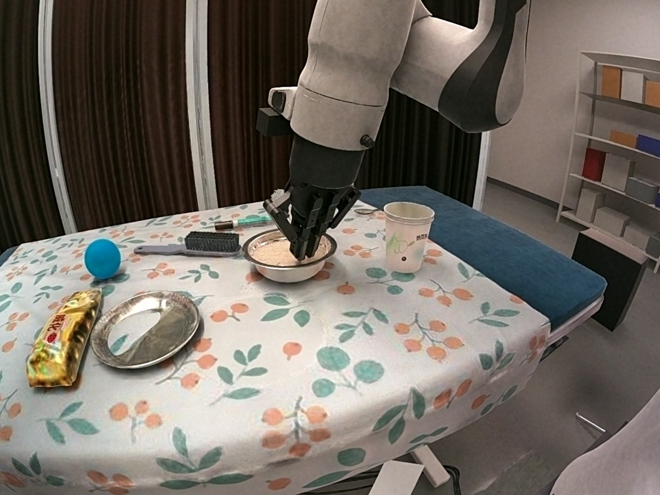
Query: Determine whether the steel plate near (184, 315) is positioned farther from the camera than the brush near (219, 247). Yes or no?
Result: no
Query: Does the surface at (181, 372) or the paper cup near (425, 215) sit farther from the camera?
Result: the paper cup near (425, 215)
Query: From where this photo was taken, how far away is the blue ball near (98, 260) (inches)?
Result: about 15.4 in
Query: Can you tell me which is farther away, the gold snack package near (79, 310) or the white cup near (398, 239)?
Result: the white cup
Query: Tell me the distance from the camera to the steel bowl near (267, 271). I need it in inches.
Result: about 16.3 in
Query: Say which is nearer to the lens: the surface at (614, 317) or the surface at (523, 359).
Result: the surface at (523, 359)
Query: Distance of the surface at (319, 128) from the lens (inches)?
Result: about 10.7 in
